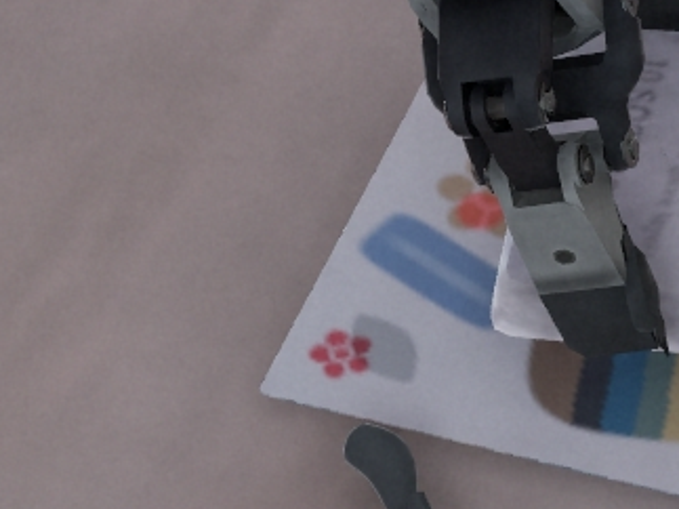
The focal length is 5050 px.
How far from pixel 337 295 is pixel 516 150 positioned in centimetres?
11.0

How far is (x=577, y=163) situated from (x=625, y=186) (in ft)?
0.19

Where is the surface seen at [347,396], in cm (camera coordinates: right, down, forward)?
(0.2, 3.3, 116.6)

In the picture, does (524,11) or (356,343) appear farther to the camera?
(356,343)

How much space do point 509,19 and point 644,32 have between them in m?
0.12

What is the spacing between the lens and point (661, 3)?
1.19 metres

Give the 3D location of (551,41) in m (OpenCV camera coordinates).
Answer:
(0.046, -0.046, 1.086)

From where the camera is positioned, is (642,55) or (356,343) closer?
(642,55)

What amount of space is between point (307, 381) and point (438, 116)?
92mm

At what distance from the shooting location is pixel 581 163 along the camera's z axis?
109.6cm

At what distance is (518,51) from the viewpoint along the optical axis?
1.08m

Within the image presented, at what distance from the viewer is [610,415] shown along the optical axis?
115.9 cm

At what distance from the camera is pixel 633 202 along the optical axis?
1.15 m

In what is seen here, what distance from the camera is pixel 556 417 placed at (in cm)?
115.9

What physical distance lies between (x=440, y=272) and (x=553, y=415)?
0.173ft

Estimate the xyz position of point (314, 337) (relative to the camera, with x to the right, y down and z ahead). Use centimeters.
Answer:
(-0.6, 1.9, 117.9)

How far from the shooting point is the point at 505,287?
1136 millimetres

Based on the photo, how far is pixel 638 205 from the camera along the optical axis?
1.15 meters

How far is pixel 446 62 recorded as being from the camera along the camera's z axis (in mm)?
1085

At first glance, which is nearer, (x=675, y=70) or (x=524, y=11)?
(x=524, y=11)

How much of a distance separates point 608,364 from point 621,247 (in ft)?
0.20
